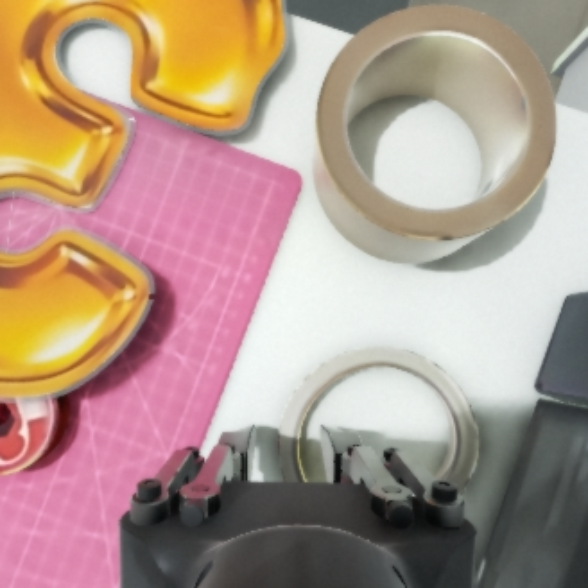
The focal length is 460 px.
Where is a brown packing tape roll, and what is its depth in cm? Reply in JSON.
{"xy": [459, 38], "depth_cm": 19.6}
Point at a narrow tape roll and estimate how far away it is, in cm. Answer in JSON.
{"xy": [303, 395], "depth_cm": 22.8}
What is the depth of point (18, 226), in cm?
24.0
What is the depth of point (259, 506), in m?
0.13
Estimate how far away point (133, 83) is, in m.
0.24
